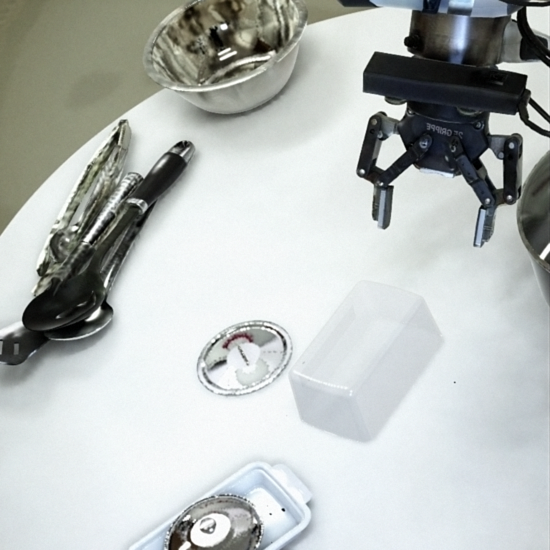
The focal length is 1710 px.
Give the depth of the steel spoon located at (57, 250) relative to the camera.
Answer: around 188 cm
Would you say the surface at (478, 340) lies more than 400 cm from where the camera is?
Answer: no
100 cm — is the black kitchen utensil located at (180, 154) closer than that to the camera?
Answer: no
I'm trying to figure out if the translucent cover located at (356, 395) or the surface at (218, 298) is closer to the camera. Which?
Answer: the translucent cover located at (356, 395)
